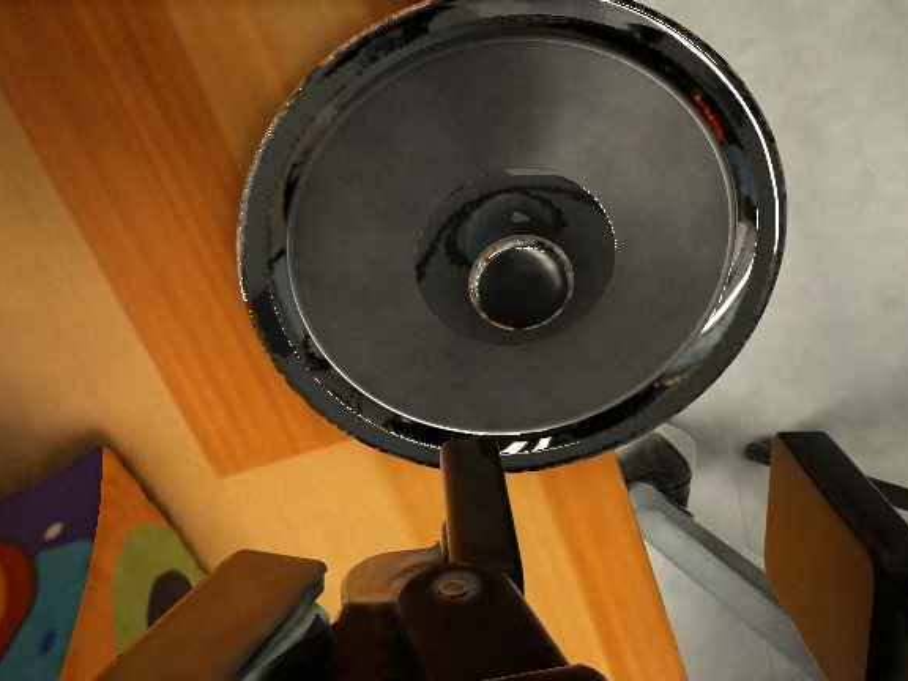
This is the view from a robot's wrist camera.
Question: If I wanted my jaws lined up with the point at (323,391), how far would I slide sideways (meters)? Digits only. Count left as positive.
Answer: 0.046

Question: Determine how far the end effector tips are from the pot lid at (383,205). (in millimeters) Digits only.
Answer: 74

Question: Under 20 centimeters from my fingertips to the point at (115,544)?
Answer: Yes.

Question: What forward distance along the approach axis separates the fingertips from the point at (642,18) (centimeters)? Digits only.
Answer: 5.4

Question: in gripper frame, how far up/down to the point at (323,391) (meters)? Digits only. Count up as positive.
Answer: -0.012

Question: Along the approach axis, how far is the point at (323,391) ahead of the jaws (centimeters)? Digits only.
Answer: 6.9

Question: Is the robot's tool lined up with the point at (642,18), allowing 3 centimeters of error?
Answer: No.

